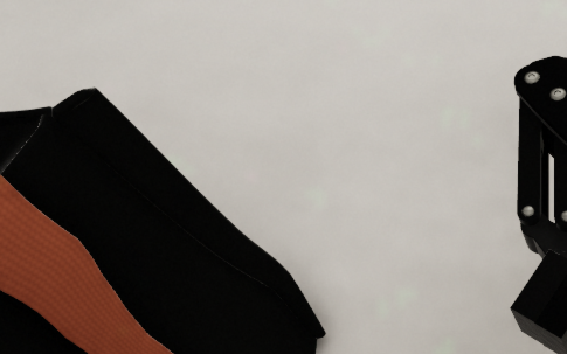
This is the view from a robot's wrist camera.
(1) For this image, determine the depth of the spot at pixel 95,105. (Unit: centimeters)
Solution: about 26.3 cm
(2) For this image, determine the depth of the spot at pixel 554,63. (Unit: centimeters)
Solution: about 23.8 cm
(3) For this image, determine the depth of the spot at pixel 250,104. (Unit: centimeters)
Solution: about 44.9 cm
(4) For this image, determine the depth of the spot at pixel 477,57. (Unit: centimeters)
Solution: about 43.0 cm
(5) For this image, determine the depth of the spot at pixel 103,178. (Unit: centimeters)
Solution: about 27.2 cm
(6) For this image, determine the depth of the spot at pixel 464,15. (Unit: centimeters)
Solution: about 44.9 cm
